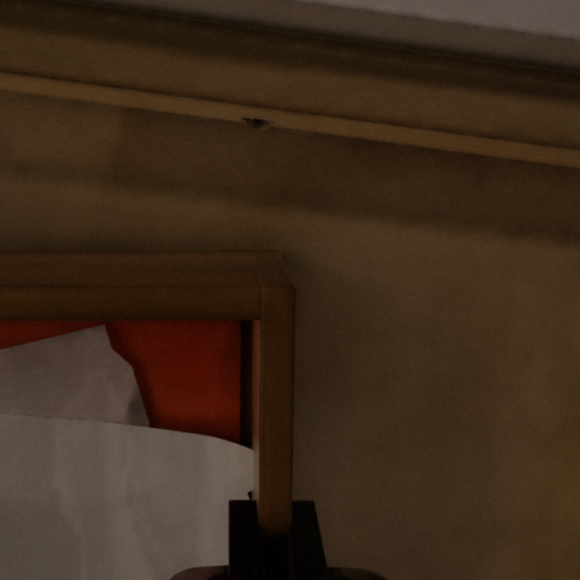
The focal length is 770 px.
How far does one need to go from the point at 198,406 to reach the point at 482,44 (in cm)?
12.3

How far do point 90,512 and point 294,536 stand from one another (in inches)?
3.02

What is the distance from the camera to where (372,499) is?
0.228 metres

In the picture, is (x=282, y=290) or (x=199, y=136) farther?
(x=199, y=136)

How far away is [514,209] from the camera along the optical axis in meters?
0.216

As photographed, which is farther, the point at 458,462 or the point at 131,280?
the point at 458,462

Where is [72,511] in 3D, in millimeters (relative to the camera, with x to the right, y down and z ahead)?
(-61, 62, 209)

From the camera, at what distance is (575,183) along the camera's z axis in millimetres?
216

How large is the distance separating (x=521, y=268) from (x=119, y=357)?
0.374ft

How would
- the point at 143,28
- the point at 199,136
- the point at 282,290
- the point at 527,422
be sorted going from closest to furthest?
the point at 143,28
the point at 282,290
the point at 199,136
the point at 527,422

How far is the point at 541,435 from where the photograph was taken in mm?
229

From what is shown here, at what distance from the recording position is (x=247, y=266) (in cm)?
17.9

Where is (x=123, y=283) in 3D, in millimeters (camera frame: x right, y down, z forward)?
(-34, -1, 154)

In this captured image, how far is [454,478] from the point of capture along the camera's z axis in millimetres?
229

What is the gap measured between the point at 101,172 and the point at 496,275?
11.2 cm

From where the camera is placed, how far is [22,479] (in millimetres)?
206

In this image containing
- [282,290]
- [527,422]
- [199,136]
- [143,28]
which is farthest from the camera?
[527,422]

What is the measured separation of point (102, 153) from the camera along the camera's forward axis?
20.4 cm

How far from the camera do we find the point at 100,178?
0.674 feet

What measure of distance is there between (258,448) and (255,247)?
0.221 feet

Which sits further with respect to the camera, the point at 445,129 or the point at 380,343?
the point at 380,343

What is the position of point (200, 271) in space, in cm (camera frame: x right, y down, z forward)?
(-2.0, -0.4, 17.0)

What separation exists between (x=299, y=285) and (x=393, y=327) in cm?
3.0
